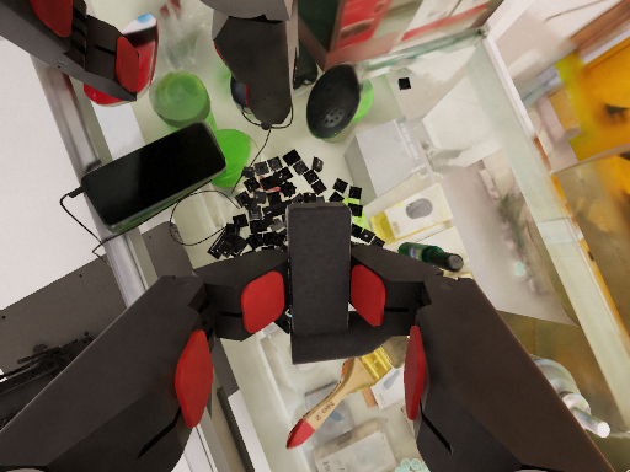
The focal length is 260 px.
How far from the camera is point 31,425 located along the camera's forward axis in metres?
0.072

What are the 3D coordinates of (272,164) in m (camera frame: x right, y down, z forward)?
(-0.059, -0.099, 0.359)

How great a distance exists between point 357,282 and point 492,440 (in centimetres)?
10.1

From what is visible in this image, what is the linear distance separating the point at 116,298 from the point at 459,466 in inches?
33.74

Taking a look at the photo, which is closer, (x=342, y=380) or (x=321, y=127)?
(x=342, y=380)

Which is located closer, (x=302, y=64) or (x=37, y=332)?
(x=302, y=64)

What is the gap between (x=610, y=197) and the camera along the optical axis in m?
0.901

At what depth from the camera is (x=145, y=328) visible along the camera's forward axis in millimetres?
107

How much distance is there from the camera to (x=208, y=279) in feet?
0.471

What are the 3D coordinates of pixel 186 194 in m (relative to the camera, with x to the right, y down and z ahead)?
(-0.172, -0.055, 0.348)

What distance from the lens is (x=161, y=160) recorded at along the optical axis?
1.114 feet

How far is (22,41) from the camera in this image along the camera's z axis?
15.0 cm

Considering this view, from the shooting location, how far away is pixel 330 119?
1.209ft

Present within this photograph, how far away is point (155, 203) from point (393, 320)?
321 mm

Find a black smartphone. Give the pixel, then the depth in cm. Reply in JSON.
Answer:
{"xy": [144, 177], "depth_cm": 33.4}

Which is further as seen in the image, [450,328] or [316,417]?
[316,417]

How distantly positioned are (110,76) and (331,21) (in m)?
0.258

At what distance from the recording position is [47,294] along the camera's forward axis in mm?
682
